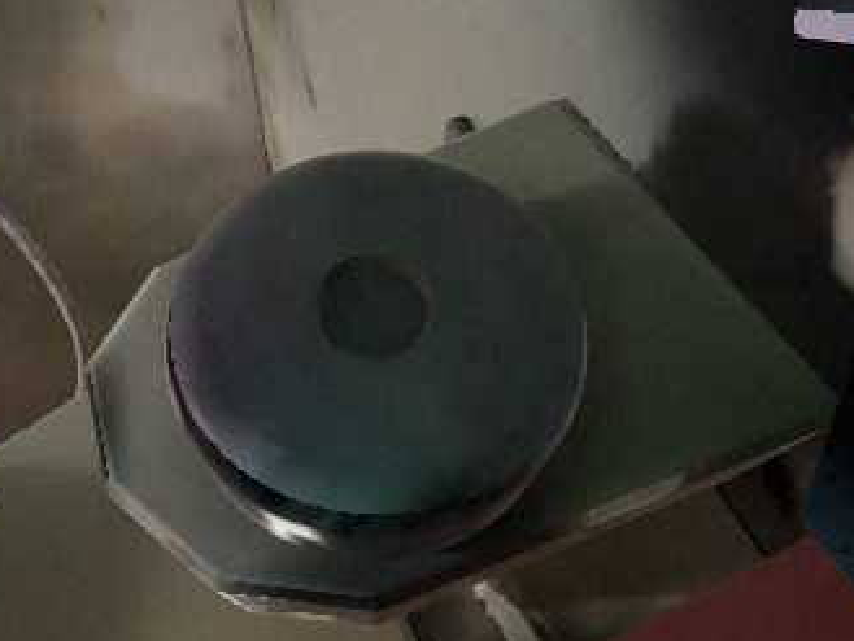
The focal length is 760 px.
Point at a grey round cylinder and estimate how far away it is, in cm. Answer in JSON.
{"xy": [432, 310], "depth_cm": 12.9}
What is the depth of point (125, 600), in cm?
21.1
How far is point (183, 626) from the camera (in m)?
0.21
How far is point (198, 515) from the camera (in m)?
0.15
